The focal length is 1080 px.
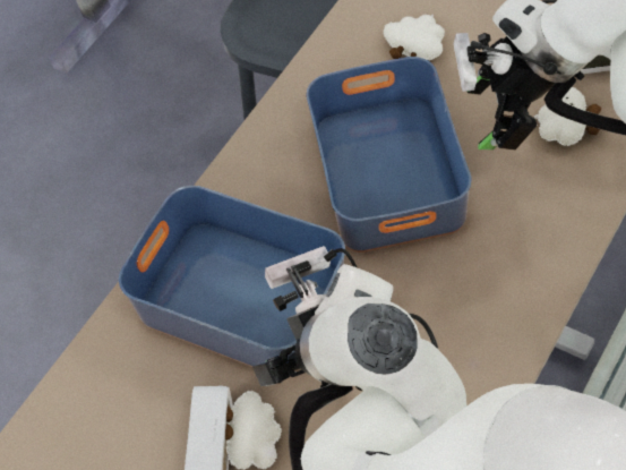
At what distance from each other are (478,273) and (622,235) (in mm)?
1151

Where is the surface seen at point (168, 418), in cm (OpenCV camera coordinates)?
(-19.7, 24.9, 146.2)

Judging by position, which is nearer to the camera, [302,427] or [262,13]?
[302,427]

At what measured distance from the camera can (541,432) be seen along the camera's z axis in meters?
0.788

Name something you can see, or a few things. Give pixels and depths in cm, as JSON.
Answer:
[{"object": "white cloud plush", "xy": [245, 438], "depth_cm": 138.0}, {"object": "blue basket", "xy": [370, 180], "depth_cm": 163.0}, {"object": "white rounded clock", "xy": [206, 455], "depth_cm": 134.9}]

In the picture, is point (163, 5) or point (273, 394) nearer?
point (273, 394)

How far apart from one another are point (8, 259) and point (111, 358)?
1.295 m

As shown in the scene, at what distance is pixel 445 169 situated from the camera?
1630mm

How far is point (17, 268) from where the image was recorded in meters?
2.701

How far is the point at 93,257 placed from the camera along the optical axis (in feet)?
8.845

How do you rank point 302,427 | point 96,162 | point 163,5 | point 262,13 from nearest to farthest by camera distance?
point 302,427 → point 262,13 → point 96,162 → point 163,5

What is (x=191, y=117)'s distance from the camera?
9.561ft

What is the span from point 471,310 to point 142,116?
1644 mm

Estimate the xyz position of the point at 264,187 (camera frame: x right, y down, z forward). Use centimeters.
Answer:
(-7.5, -7.3, 166.2)

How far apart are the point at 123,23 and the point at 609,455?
2.614m

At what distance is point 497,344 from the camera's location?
4.825 feet

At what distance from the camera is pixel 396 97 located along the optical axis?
170.8 cm

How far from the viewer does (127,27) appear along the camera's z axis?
3.126 metres
